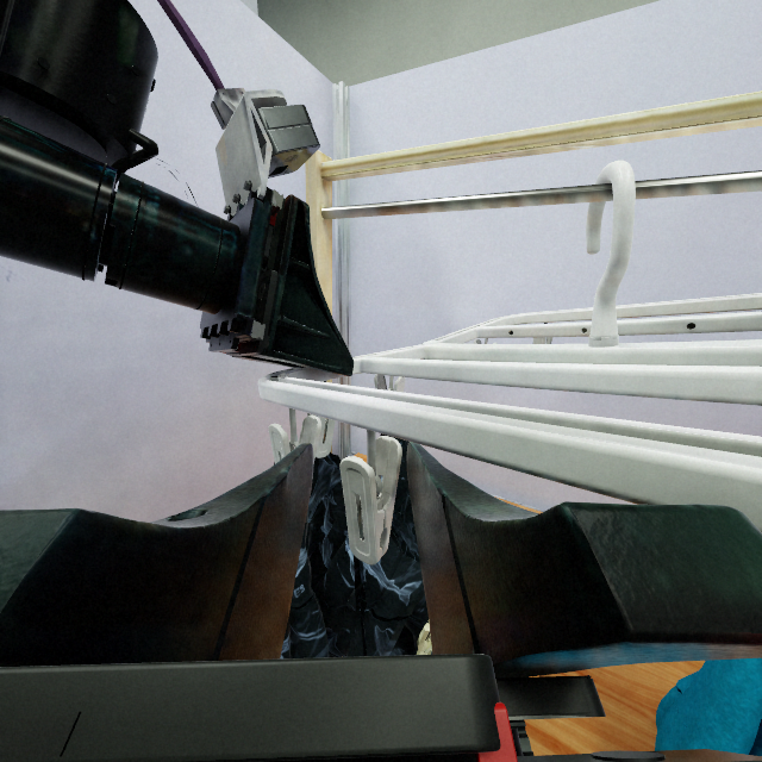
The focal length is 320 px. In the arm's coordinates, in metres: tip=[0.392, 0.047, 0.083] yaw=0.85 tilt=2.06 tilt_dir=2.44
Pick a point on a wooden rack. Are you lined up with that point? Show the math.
Wooden rack: pixel (704, 117)
Spot straight below the gripper: (358, 497)
Offset right in the picture ≈ 0.177 m
Offset up in the picture ≈ 0.071 m
Picture right, in the arm's axes = (cos(yaw), sin(yaw)) = (cos(0.85), sin(0.85)) = (0.660, 0.751)
Picture up, in the arm's axes = (-sin(yaw), cos(yaw)) = (-0.751, 0.660)
Move = offset right * picture right + offset up * picture up = 0.177 * (0.660, 0.751) + 0.071 * (-0.751, 0.660) = (0.063, 0.180) m
Target = tip + move = (0.392, 0.047) + (0.063, 0.180) = (0.455, 0.227) m
Length of the move = sqrt(0.063^2 + 0.180^2) = 0.191 m
Lined up (within 0.02 m)? 0.191 >= 0.02, so no
